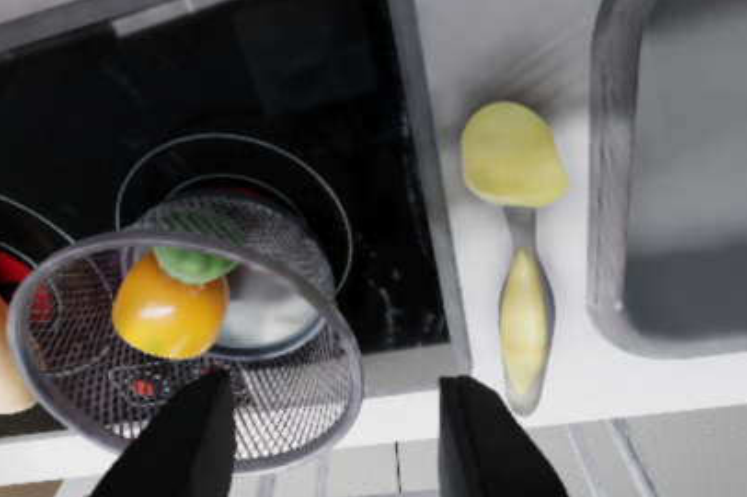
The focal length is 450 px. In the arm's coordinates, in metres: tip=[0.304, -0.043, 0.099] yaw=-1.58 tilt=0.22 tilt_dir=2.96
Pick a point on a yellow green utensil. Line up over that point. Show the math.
Yellow green utensil: pixel (516, 155)
Going straight down, the gripper lands at: (339, 335)
Error right in the image: about 0.051 m
Error up in the image: about 0.039 m
Image right, in the arm's axes = (cos(yaw), sin(yaw)) = (cos(-1.58), sin(-1.58)) = (-0.009, -1.000)
Image up, in the arm's axes = (-sin(yaw), cos(yaw)) = (1.000, -0.009)
Move = error right * image right + error up * image up = 0.051 * (-0.009, -1.000) + 0.039 * (1.000, -0.009) = (0.039, -0.051) m
Target = tip + move = (0.304, -0.043) + (0.039, -0.051) = (0.343, -0.094) m
Distance to move = sqrt(0.039^2 + (-0.051)^2) = 0.064 m
Lined up before moving (within 0.02 m)? 0.064 >= 0.02, so no
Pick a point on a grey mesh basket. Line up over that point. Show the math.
Grey mesh basket: pixel (282, 273)
Going straight down, the gripper lands at: (339, 335)
Error right in the image: about -0.014 m
Error up in the image: about 0.021 m
Image right, in the arm's axes = (cos(yaw), sin(yaw)) = (cos(-1.58), sin(-1.58)) = (-0.009, -1.000)
Image up, in the arm's axes = (-sin(yaw), cos(yaw)) = (1.000, -0.009)
Move = error right * image right + error up * image up = -0.014 * (-0.009, -1.000) + 0.021 * (1.000, -0.009) = (0.021, 0.014) m
Target = tip + move = (0.304, -0.043) + (0.021, 0.014) = (0.325, -0.029) m
Distance to move = sqrt(0.021^2 + 0.014^2) = 0.025 m
Lined up before moving (within 0.02 m)? 0.025 >= 0.02, so no
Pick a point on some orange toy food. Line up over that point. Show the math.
Orange toy food: pixel (164, 300)
Going straight down, the gripper lands at: (339, 335)
Error right in the image: about -0.058 m
Error up in the image: about -0.006 m (measured in the arm's xy plane; from this camera angle, the point appears above the landing spot)
Image right, in the arm's axes = (cos(yaw), sin(yaw)) = (cos(-1.58), sin(-1.58)) = (-0.009, -1.000)
Image up, in the arm's axes = (-sin(yaw), cos(yaw)) = (1.000, -0.009)
Move = error right * image right + error up * image up = -0.058 * (-0.009, -1.000) + (-0.006) * (1.000, -0.009) = (-0.005, 0.058) m
Target = tip + move = (0.304, -0.043) + (-0.005, 0.058) = (0.299, 0.015) m
Distance to move = sqrt((-0.005)^2 + 0.058^2) = 0.058 m
Lined up before moving (within 0.02 m)? 0.058 >= 0.02, so no
